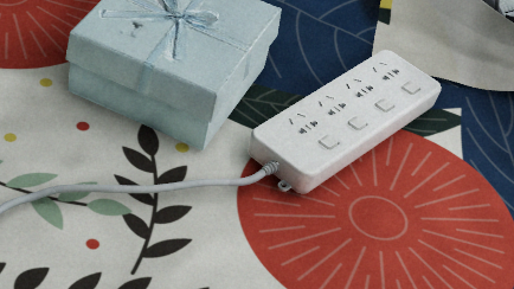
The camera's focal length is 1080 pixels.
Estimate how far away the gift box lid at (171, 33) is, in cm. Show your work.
Real span ≈ 15.4 cm
Endpoints: (98, 3), (252, 68)
Span in the image = √((252 - 98)² + (68 - 3)²) = 167 px
Depth = focal length × real span / span in the image = 1080 × 15.4 / 167 = 99.6 cm
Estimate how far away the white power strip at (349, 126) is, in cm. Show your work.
Real span ≈ 7.7 cm
Endpoints: (322, 86), (366, 152)
Span in the image = √((366 - 322)² + (152 - 86)²) = 79 px
Depth = focal length × real span / span in the image = 1080 × 7.7 / 79 = 105.3 cm
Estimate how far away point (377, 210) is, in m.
0.95
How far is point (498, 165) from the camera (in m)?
1.01
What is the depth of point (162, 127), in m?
0.99
